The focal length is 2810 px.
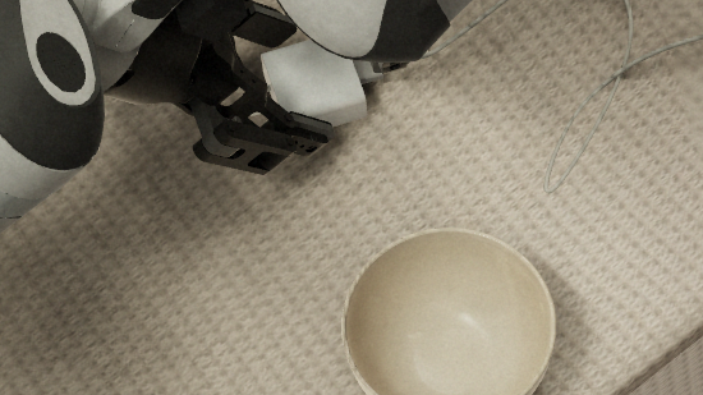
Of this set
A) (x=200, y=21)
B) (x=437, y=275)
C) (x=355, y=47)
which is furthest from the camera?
(x=437, y=275)

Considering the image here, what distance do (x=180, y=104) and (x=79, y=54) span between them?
15.7 cm

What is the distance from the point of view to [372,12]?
49.44 inches

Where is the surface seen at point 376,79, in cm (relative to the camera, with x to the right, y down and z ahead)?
(1.4, -6.8, 161.7)

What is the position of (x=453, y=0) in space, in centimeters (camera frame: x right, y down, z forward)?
(4.6, -9.0, 127.7)

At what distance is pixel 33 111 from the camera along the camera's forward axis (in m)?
1.329

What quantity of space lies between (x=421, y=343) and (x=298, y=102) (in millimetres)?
159

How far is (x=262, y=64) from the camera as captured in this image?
5.319 ft

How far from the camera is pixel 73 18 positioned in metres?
1.375

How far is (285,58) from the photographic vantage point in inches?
63.34

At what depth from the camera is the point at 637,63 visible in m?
1.616

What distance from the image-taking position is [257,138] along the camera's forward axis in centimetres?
151.9

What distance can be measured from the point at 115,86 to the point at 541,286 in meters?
0.251

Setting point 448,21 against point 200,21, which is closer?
point 448,21

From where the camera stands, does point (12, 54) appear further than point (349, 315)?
No

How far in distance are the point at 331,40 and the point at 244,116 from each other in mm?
268

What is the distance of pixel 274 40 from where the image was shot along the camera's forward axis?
1.626 m

